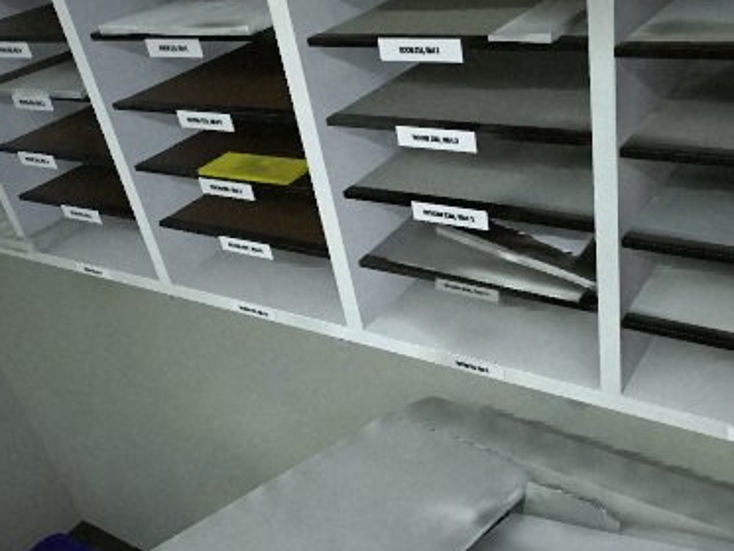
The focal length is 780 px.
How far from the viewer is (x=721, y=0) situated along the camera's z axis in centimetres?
48.7

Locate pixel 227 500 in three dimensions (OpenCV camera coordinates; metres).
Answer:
(-0.315, 0.511, 1.795)

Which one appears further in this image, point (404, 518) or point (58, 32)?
point (58, 32)

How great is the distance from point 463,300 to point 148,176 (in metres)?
0.342

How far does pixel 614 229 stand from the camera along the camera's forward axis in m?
0.496

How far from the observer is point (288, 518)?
0.712m

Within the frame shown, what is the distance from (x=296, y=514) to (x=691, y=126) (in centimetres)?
47.6

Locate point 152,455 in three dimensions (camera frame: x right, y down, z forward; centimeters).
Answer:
(-51.0, 43.0, 190.1)

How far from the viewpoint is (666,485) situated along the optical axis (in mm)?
796

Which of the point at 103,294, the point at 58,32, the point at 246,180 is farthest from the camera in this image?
the point at 103,294

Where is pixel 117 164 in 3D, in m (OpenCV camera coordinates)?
(-0.245, -0.109, 0.786)

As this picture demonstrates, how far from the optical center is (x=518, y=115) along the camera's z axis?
547mm

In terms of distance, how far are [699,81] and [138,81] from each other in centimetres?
51.5

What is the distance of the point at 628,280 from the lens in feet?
1.751

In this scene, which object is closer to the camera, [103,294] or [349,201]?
[349,201]

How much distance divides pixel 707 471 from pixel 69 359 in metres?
1.455

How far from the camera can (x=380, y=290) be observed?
71.4 cm

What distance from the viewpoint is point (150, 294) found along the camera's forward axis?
1.506m

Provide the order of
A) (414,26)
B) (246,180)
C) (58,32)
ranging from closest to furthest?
(414,26)
(246,180)
(58,32)

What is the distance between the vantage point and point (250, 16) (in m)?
0.622

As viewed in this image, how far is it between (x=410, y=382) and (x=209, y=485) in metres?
0.806

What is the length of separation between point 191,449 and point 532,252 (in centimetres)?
132.9

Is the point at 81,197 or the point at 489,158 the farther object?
the point at 81,197
